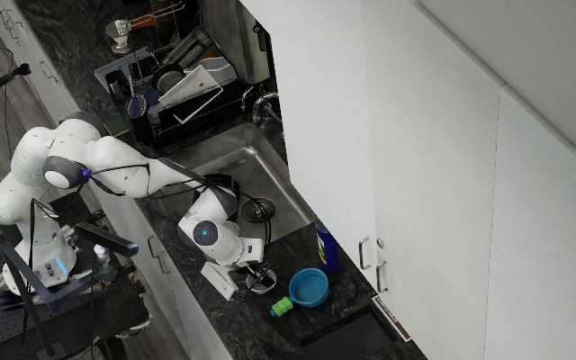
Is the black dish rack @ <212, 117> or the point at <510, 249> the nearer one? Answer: The point at <510, 249> is the nearer one.
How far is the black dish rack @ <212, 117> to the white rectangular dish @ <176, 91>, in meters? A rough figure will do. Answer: It's about 0.2 m.
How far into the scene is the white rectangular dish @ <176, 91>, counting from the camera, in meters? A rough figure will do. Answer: 3.6 m from the camera.
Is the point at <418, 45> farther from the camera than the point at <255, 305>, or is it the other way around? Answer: the point at <255, 305>
